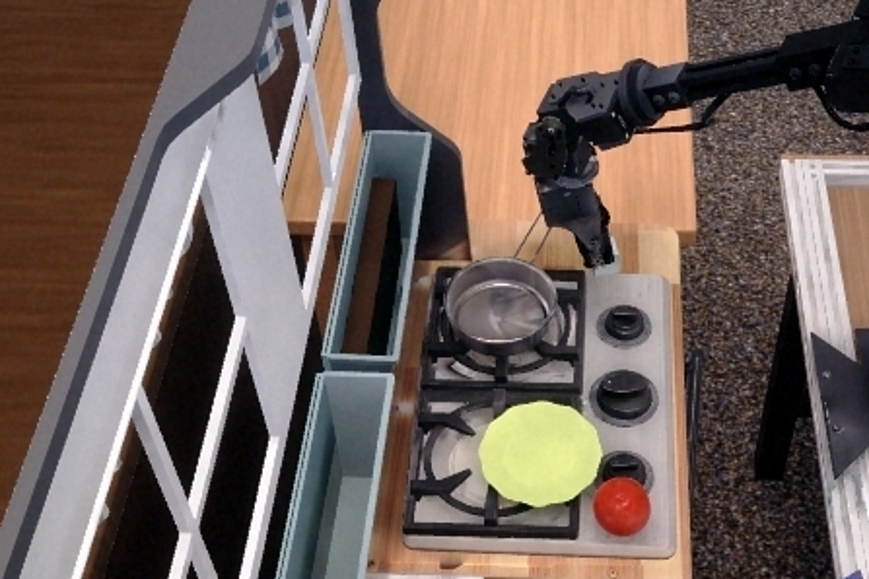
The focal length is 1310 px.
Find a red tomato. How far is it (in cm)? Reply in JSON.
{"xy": [615, 504], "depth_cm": 99.5}
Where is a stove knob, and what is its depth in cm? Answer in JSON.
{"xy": [636, 391], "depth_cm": 109.2}
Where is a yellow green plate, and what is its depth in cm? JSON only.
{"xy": [525, 455], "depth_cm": 104.3}
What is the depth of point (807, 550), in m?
1.628
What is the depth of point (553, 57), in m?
1.477
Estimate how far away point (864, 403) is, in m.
1.083
